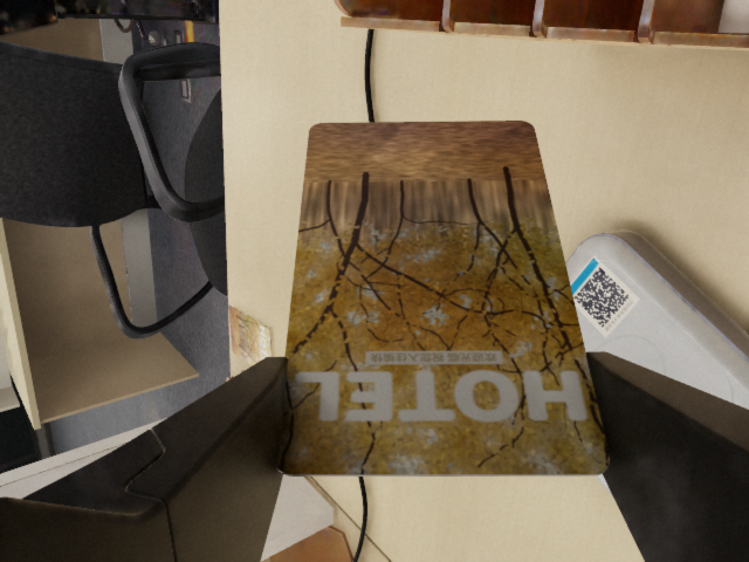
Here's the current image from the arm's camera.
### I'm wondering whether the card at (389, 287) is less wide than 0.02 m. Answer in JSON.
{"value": false}

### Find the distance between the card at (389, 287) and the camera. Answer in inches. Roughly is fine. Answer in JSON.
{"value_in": 5}

